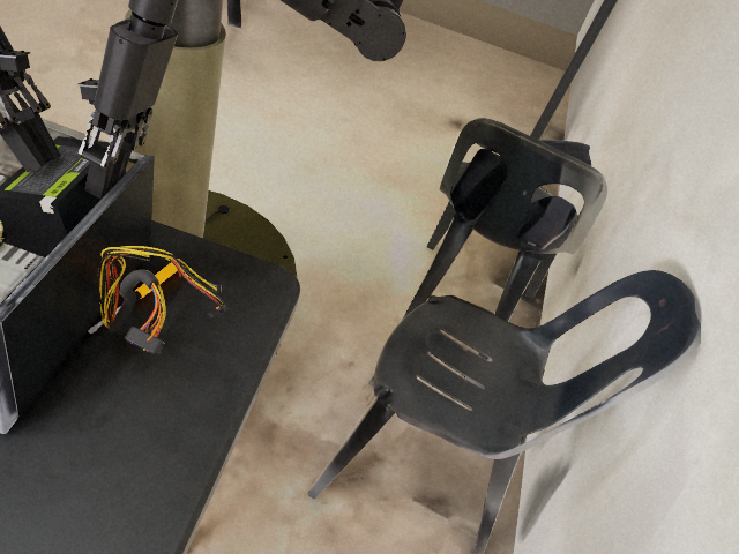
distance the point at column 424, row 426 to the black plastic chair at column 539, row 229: 0.64 meters
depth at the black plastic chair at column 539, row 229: 1.68 meters
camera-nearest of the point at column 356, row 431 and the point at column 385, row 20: The point at column 385, row 20
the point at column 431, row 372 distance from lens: 1.44 meters
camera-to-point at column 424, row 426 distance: 1.31 meters
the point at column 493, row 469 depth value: 1.42 meters
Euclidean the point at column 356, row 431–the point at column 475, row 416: 0.25 meters
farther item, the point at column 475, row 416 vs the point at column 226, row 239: The point at column 226, row 239
